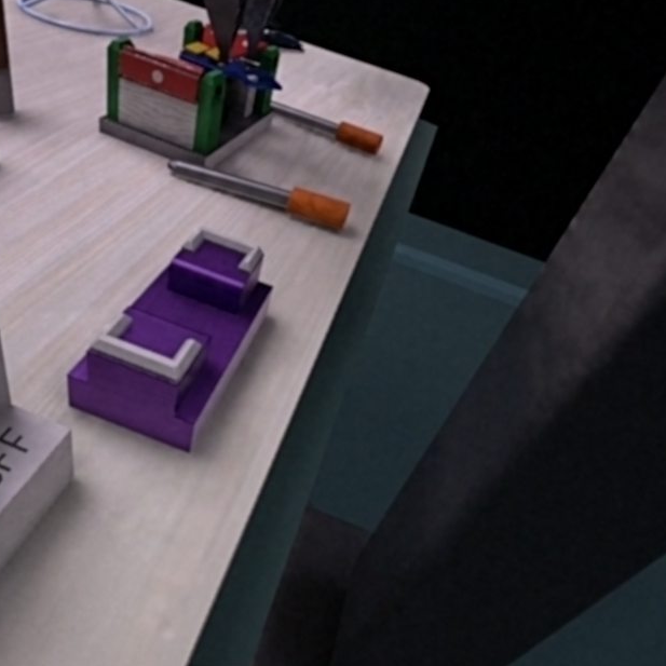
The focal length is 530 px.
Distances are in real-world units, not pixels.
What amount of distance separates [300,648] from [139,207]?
0.471m

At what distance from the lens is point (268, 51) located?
40.2cm

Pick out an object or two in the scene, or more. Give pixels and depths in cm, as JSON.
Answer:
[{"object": "purple block", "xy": [175, 384], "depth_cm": 17.6}, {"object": "wire display stand", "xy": [26, 4], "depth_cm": 50.5}]

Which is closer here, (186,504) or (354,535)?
(186,504)

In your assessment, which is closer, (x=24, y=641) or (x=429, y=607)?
(x=24, y=641)

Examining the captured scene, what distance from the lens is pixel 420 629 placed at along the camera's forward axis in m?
0.391

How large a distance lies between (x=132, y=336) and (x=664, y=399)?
8.37 inches

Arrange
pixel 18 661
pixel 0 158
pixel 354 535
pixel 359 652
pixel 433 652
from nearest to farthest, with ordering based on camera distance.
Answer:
1. pixel 18 661
2. pixel 0 158
3. pixel 433 652
4. pixel 359 652
5. pixel 354 535

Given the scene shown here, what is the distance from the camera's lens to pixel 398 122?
21.62 inches

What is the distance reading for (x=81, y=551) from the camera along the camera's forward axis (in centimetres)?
16.3

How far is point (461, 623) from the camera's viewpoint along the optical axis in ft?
1.216

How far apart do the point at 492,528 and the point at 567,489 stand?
5.2cm

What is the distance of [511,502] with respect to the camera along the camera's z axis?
0.287 m

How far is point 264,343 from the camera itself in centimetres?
25.2

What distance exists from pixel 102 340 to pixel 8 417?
0.036 m

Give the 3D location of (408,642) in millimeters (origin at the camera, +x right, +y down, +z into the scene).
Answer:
(55, 227, 406)

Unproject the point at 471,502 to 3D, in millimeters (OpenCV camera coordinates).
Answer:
(75, 93, 302)

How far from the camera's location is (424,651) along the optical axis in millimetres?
408
